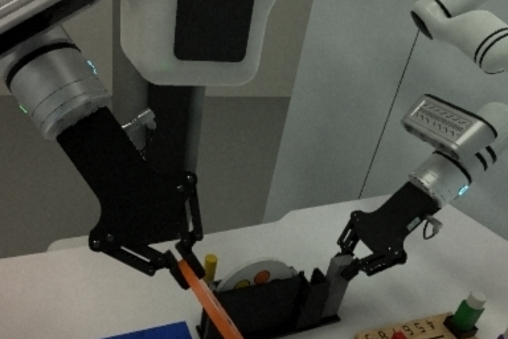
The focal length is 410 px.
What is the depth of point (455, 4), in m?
0.603
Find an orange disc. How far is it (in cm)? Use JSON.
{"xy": [222, 327], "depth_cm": 25.8}
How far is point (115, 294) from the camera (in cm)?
54.3
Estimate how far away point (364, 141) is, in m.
1.125
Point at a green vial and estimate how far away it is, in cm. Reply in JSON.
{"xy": [461, 318], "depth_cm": 55.5}
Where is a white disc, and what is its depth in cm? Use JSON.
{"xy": [255, 274], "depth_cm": 47.5}
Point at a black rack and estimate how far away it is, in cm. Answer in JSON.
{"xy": [291, 298], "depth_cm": 51.5}
